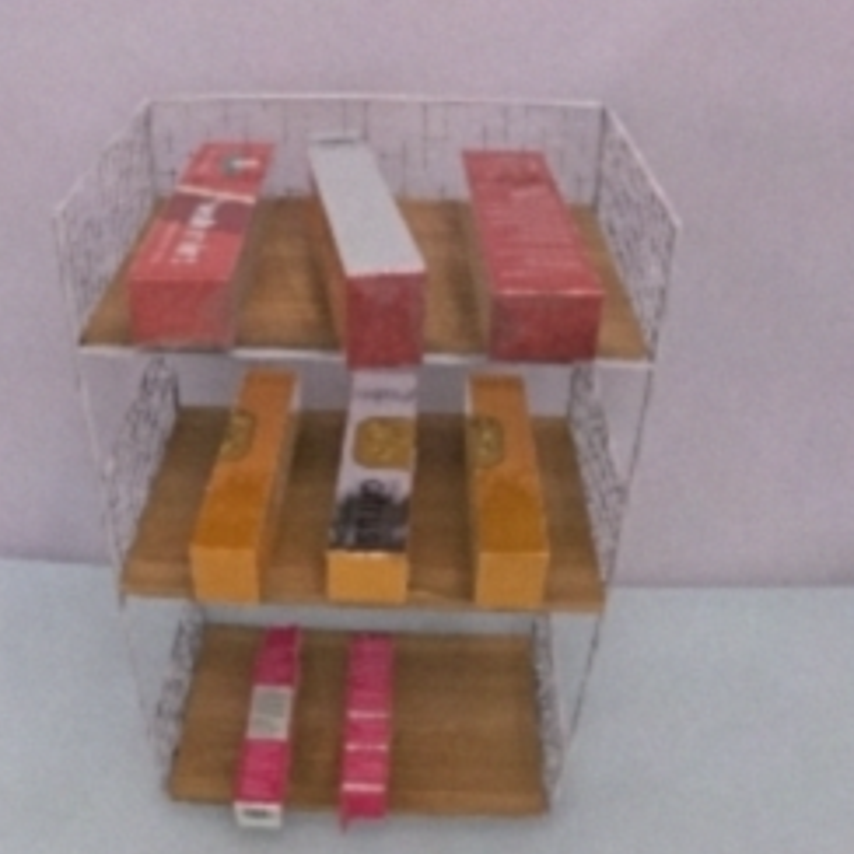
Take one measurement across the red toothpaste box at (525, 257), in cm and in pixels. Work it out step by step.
Actual size ≈ 6.1 cm
Edges: (469, 268), (584, 246)
Size in the image = √((584 − 469)² + (268 − 246)²) = 117 px
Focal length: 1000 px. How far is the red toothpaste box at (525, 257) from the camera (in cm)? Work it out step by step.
Distance from the camera = focal length × actual size ÷ size in the image = 1000 × 6.1 ÷ 117 = 52.1 cm
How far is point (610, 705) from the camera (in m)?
0.801
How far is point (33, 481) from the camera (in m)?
0.918
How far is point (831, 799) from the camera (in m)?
0.695
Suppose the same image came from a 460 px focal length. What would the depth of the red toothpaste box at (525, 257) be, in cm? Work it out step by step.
Distance from the camera = focal length × actual size ÷ size in the image = 460 × 6.1 ÷ 117 = 24.0 cm
